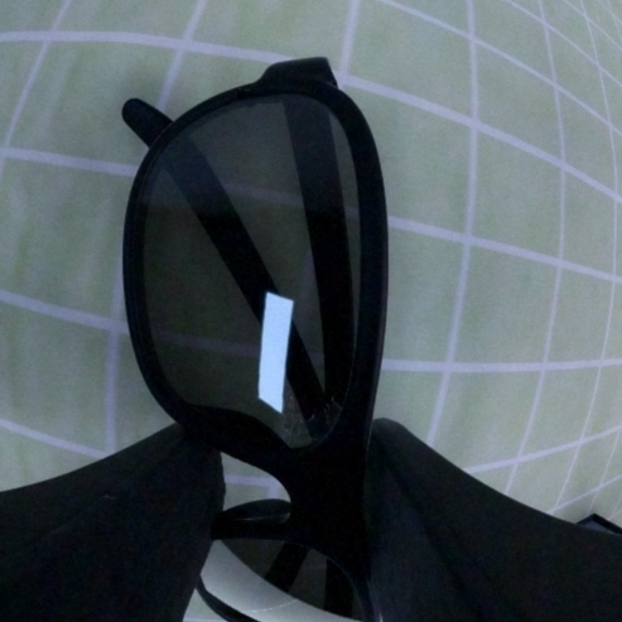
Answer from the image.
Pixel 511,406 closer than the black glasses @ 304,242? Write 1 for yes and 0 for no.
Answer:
0
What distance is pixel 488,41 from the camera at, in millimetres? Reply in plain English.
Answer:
Pixel 488,41 sits about 93mm away.
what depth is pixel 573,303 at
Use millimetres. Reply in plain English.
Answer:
Approximately 113mm.
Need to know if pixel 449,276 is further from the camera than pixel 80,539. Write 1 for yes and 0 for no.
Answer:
1
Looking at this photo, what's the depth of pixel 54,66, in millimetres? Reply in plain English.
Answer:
It's roughly 65mm from the lens.
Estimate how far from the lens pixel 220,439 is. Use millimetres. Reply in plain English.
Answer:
The camera is 52mm from pixel 220,439.
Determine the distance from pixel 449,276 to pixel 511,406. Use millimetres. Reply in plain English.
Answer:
Straight line: 57mm.
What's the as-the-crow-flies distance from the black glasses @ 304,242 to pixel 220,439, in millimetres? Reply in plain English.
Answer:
Around 33mm.
